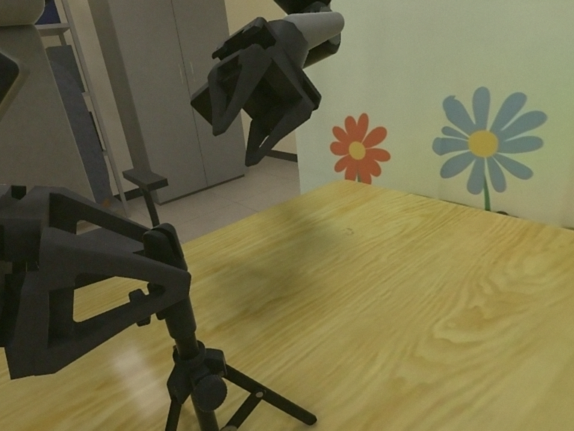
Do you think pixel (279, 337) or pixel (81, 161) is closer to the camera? Pixel (279, 337) is closest.
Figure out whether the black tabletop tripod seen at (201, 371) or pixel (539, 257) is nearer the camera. The black tabletop tripod seen at (201, 371), it seems.
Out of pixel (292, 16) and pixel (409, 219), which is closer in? Pixel (292, 16), it seems.
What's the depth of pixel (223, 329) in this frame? Roughly 41.7 cm.
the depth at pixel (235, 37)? Estimated at 33.3 cm.
